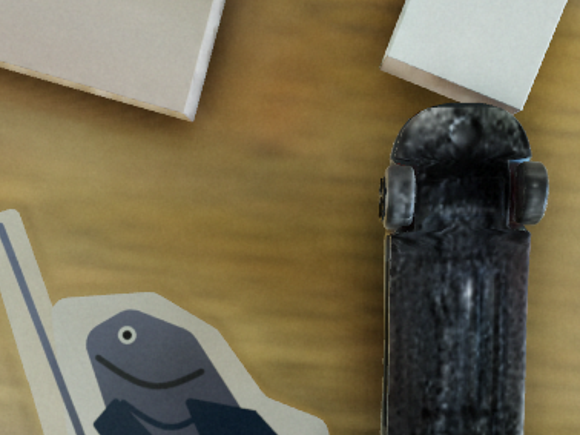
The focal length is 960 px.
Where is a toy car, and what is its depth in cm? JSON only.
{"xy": [462, 234], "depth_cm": 15.5}
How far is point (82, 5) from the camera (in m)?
0.16
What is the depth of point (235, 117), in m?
0.17
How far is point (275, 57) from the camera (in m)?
0.17
